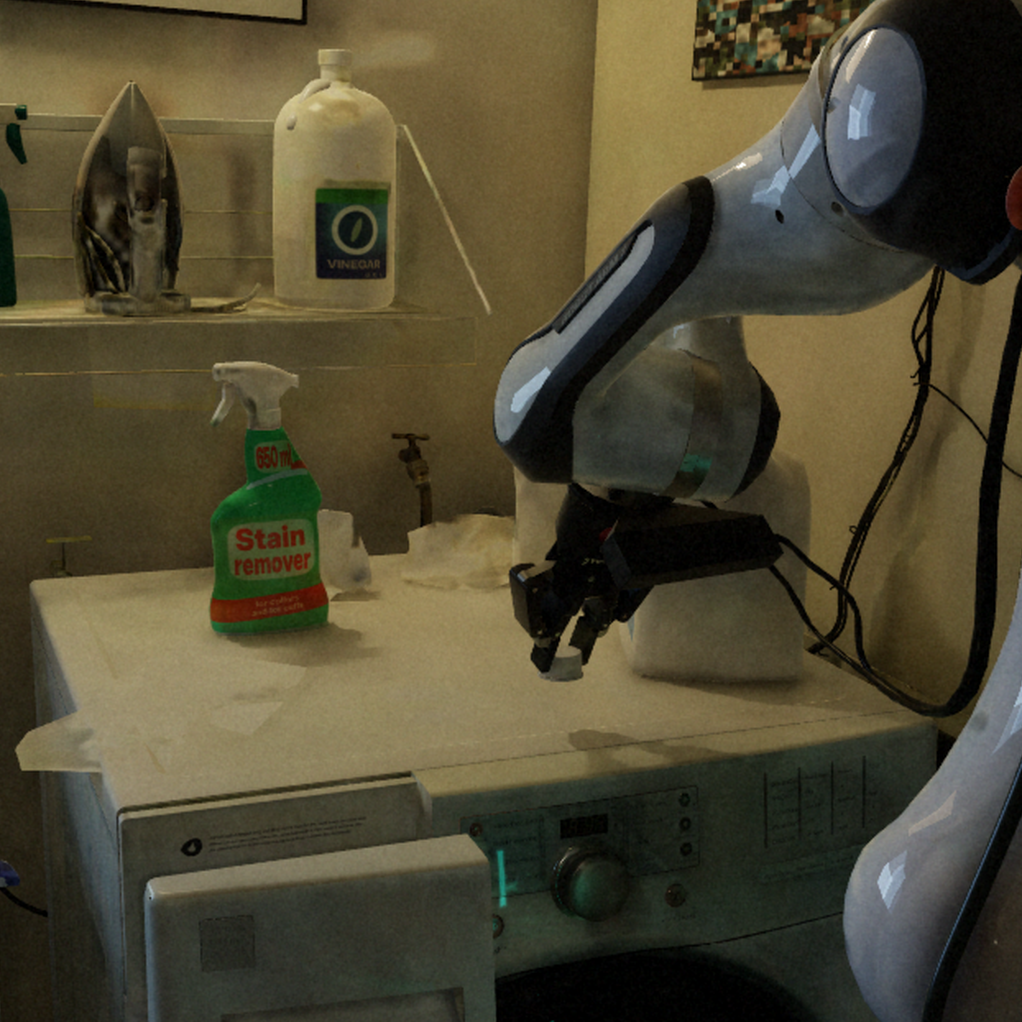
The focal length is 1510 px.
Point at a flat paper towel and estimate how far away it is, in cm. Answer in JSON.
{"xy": [140, 697], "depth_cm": 128.4}
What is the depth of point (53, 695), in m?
1.46
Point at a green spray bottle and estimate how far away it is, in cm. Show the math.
Pixel: (276, 533)
Edges: (257, 430), (270, 633)
Apparent span = √((270 − 257)² + (633 − 430)²) = 203 px
Actual span ≈ 19.8 cm
Depth = focal length × actual span ÷ apparent span = 1510 × 19.8 ÷ 203 = 147.3 cm
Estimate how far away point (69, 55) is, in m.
1.76
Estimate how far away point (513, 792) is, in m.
1.12
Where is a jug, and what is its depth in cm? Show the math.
Pixel: (349, 183)
Edges: (334, 49), (334, 308)
Apparent span = 308 − 49 = 259 px
Actual span ≈ 29.6 cm
Depth = focal length × actual span ÷ apparent span = 1510 × 29.6 ÷ 259 = 172.6 cm
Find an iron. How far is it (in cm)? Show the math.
Pixel: (132, 166)
Edges: (74, 265), (183, 197)
Apparent span = √((183 − 74)² + (265 − 197)²) = 128 px
Actual span ≈ 14.5 cm
Depth = focal length × actual span ÷ apparent span = 1510 × 14.5 ÷ 128 = 171.1 cm
